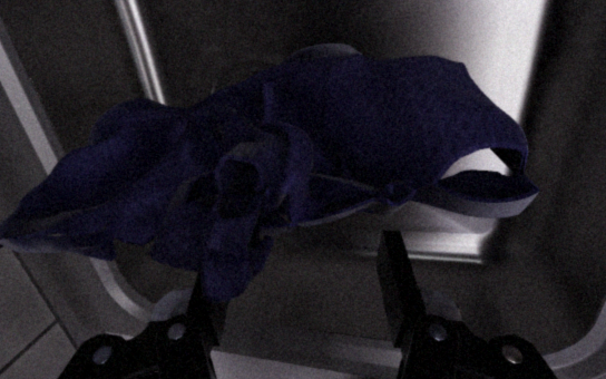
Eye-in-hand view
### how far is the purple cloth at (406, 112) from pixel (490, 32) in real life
about 20.8 cm

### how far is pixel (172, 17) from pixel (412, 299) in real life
about 34.9 cm

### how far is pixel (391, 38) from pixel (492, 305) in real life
about 26.9 cm

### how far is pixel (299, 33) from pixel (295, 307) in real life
about 27.1 cm

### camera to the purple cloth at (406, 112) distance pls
about 12.8 cm

